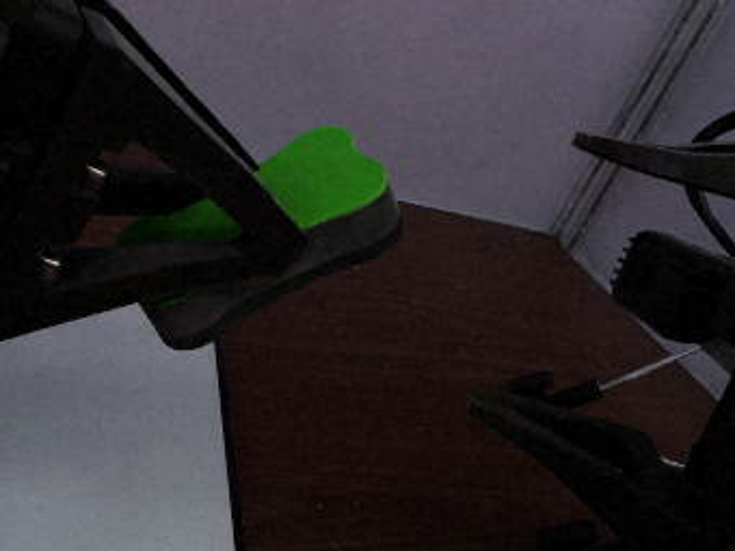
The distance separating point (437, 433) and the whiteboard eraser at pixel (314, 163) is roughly 339 mm.
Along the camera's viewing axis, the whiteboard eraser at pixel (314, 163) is 215 mm out.
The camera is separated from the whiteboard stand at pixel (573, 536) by 435 mm.
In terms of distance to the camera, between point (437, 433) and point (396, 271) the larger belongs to point (396, 271).
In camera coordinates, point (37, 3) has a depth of 128 mm.
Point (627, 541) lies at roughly 260 mm from the camera.
